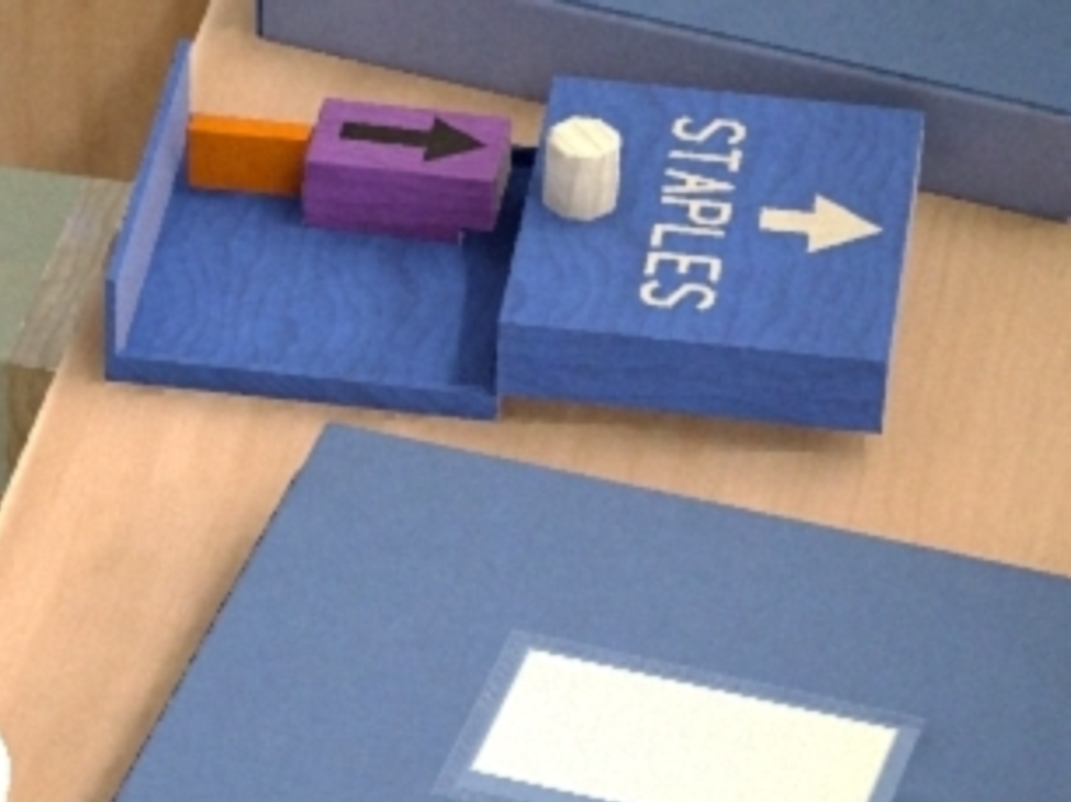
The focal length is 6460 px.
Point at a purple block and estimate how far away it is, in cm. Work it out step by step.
Position in the image: (400, 166)
Edge pixels: (304, 161), (507, 183)
Span in the image = sqrt((507 - 304)**2 + (183 - 161)**2) = 204 px
Actual span ~ 5.3 cm
Depth = focal length * actual span / span in the image = 6460 * 5.3 / 204 = 167.8 cm
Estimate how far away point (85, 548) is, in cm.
158.9
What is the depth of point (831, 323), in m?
1.60
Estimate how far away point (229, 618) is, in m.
1.51
